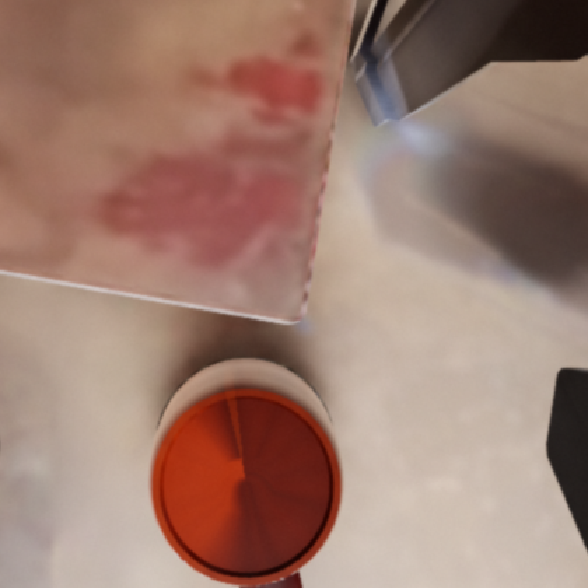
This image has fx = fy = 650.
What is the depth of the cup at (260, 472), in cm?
16.8
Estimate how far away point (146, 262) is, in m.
0.174
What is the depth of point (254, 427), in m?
0.172
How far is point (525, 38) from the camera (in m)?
0.147
